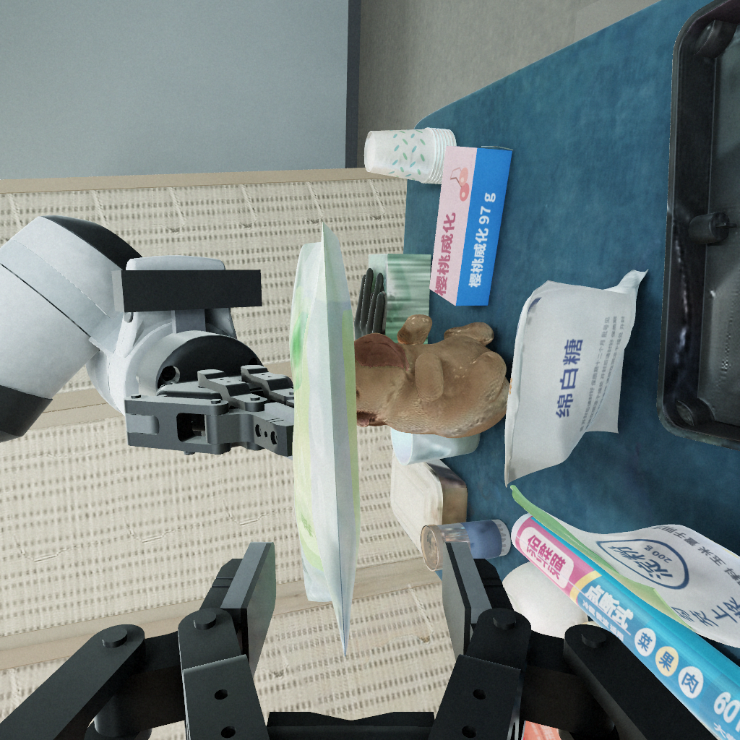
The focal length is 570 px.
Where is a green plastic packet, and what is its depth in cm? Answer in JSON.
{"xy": [333, 365], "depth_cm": 17.8}
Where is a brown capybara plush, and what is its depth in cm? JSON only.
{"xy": [437, 389], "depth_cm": 59.8}
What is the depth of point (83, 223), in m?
0.41
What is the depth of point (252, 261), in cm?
122.5
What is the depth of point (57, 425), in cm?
103.7
